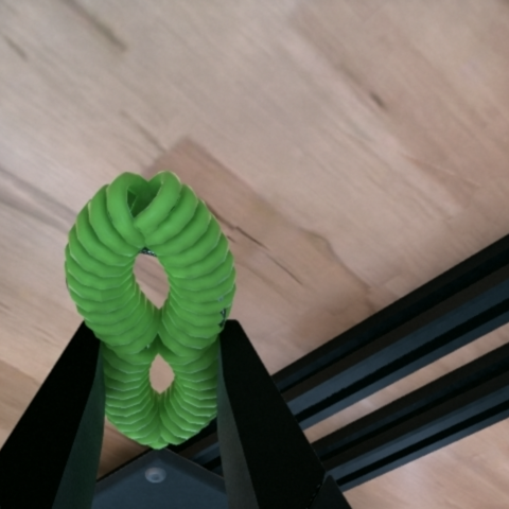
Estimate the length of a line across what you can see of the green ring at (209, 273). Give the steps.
True span ≈ 2.4 cm
Opposite edges: (89, 326), (235, 283)
Apparent span = sqrt((235 - 89)^2 + (326 - 283)^2) = 152 px
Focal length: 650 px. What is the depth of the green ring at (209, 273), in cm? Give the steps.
Distance = focal length * true span / apparent span = 650 * 2.4 / 152 = 10.3 cm
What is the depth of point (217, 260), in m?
0.094
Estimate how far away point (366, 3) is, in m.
0.178
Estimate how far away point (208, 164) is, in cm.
21.3
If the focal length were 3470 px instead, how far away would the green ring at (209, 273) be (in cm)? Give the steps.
Distance = focal length * true span / apparent span = 3470 * 2.4 / 152 = 54.8 cm
